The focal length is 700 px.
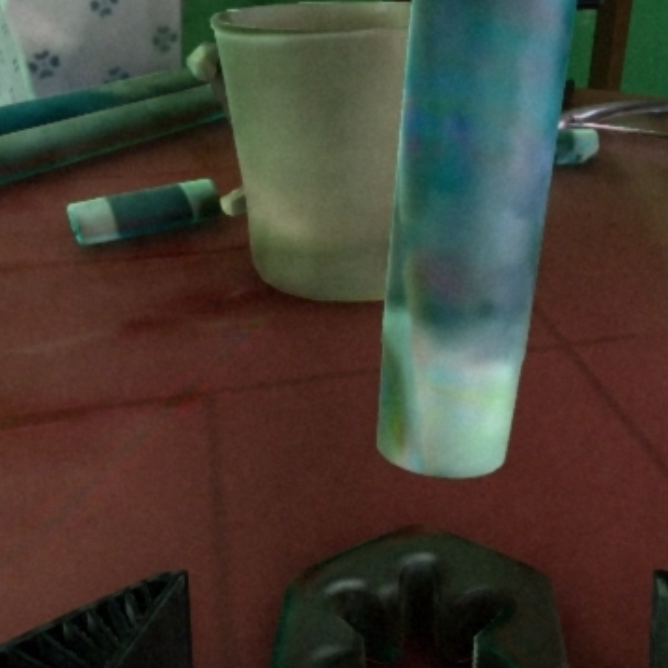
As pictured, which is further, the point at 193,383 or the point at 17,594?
the point at 193,383

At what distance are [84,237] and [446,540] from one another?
265 mm

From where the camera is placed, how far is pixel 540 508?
179 mm

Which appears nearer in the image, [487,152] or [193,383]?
[487,152]

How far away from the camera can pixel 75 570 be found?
17.7 centimetres

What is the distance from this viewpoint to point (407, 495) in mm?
188

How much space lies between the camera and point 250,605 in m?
0.161

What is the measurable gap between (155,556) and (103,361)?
10.4 cm

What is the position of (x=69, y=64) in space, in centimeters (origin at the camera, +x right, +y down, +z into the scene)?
(-21.9, -22.6, 64.3)

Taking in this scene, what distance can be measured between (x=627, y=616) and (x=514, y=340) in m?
0.094

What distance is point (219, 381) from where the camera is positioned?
0.246 meters

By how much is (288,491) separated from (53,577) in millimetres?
60

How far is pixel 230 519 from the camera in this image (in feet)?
0.613

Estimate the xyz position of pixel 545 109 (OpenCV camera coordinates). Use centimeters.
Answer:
(2.7, -2.8, 8.6)

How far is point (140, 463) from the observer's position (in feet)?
0.691

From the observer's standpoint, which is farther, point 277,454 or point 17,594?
point 277,454

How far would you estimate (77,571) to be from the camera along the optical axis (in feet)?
0.578
